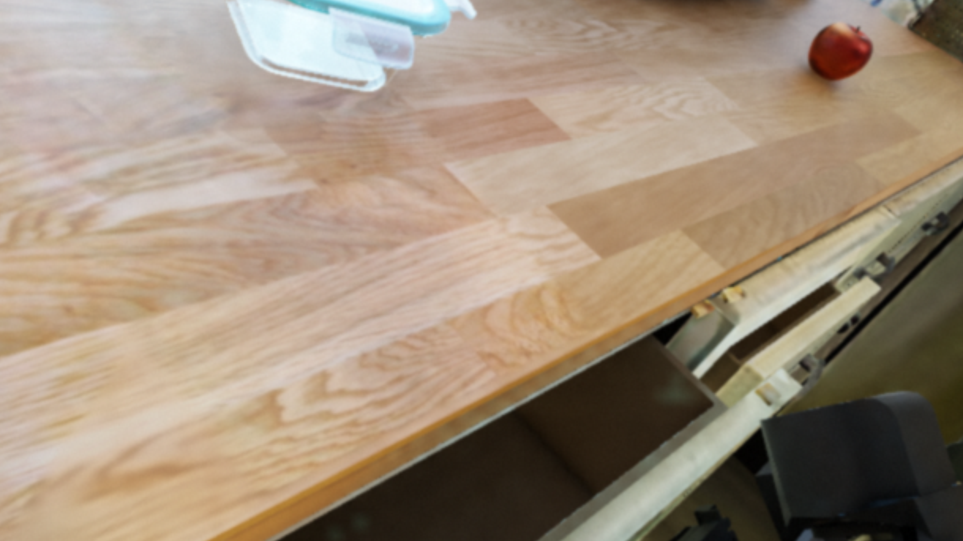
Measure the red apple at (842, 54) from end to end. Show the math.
True size ~ 6.6 cm
Edge pixels: (819, 31), (858, 70)
Apparent size = sqrt((858 - 819)**2 + (70 - 31)**2) = 55 px
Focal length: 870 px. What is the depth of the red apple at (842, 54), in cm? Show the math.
Depth = focal length * true size / apparent size = 870 * 6.6 / 55 = 104.4 cm
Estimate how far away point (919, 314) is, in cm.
167.3
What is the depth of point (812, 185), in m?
0.78
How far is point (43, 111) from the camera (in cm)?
40.1
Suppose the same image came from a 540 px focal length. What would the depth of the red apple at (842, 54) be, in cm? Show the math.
Depth = focal length * true size / apparent size = 540 * 6.6 / 55 = 64.8 cm
